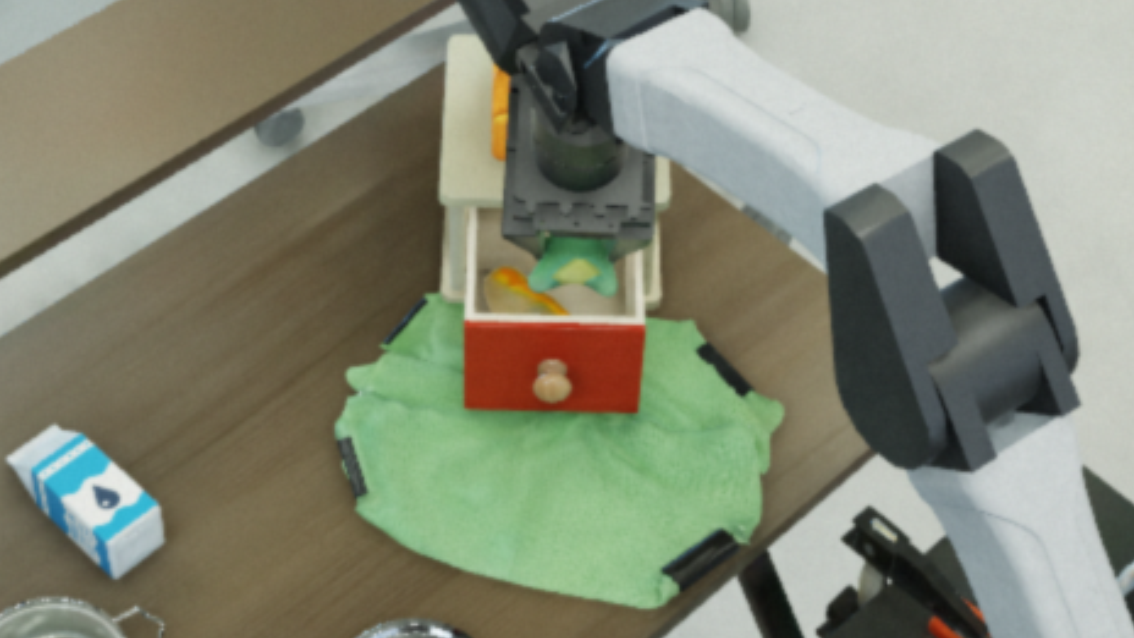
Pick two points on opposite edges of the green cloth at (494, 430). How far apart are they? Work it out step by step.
Physical size ≈ 26.6 cm
Endpoints: (347, 401), (759, 483)
Apparent size = sqrt((759 - 347)^2 + (483 - 401)^2) = 420 px
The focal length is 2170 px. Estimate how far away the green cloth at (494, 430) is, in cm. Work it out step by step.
Distance = focal length * physical size / apparent size = 2170 * 26.6 / 420 = 137.4 cm
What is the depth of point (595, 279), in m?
1.329
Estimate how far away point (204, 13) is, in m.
1.487
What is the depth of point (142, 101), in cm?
142.4
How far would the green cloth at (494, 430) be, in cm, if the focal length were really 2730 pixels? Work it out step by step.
Distance = focal length * physical size / apparent size = 2730 * 26.6 / 420 = 172.9 cm
